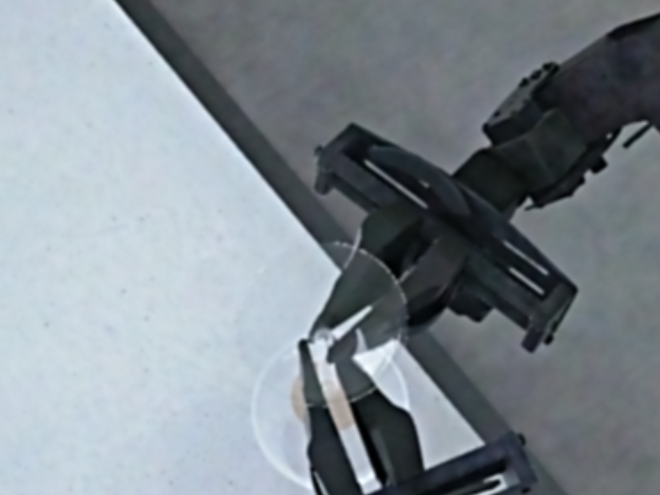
Does the point at (643,257) fall at a range of less than 1100 millimetres from the camera?

No.

What depth does the camera see the point at (510,281) at?

Roughly 741 millimetres.

Is the camera more than 300 millimetres away from the point at (326,465)?

Yes.

What's the range from the camera to the point at (517,354)?

Roughly 1911 millimetres.

Give the depth of the point at (120,178) relative to the camera.

Roughly 985 millimetres.

What's the distance to the point at (576,114) from the camera position?

Roughly 817 millimetres.

What distance is the point at (8,113) from the camera at?

Roughly 1004 millimetres.

Distance, the point at (510,281) to the point at (8,113)?

Roughly 416 millimetres.

